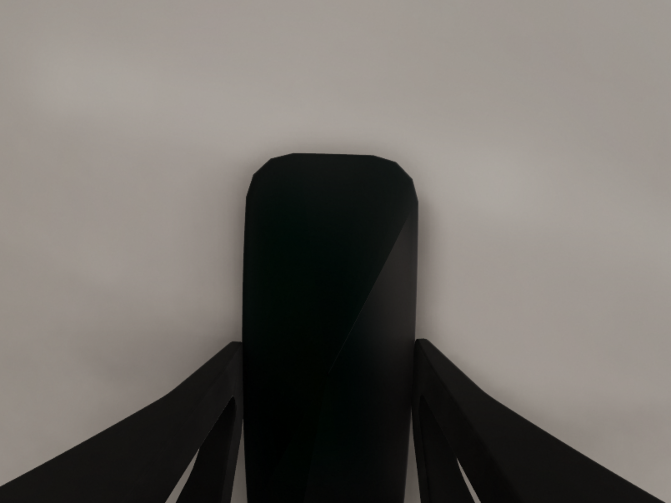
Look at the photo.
**Any idea how far the point at 72,295 is from the point at 549,155, in cm? Number only.**
16.4

**Any idea how far the point at 473,170 is from the point at 149,187, in cm? Number only.**
10.1

**Any idea how far the point at 302,450 is from the point at 83,28, in cm? Number only.**
16.1

**How far does the camera sit from the point at 556,226, in cm? Number only.**
12.5

**What depth would a depth sensor at the camera report for the point at 549,155, in cm? Number only.**
12.5

**What depth would a depth sensor at the camera report for the point at 473,170, in cm? Number only.**
12.5

**How far does the point at 83,28 lie from the point of view of this shot, in cm? Number only.**
12.5

**Check whether the distance from the camera to the point at 149,187 exceeds 30 centimetres. Answer yes or no.**
No.

